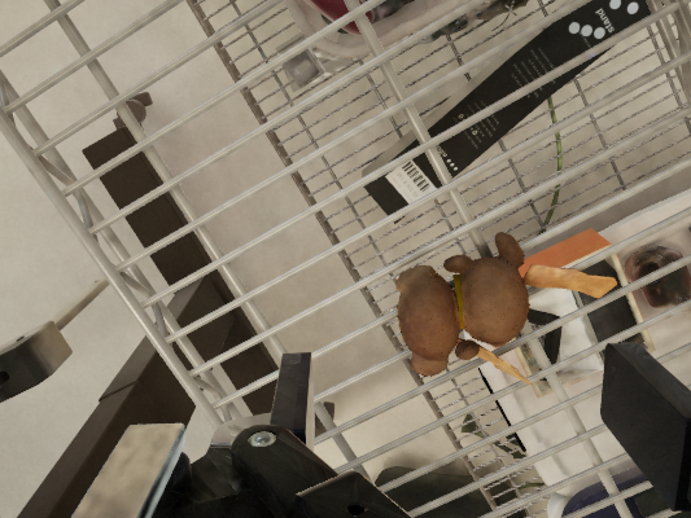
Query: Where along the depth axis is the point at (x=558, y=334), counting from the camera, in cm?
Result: About 68 cm.
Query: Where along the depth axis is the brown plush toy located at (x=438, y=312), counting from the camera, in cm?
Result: About 26 cm.
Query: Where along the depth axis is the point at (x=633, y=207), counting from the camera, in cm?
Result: About 78 cm.
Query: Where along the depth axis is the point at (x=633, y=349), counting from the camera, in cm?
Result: About 15 cm.
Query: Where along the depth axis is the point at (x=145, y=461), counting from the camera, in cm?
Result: About 10 cm.
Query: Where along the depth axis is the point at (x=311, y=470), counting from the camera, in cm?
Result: About 11 cm.
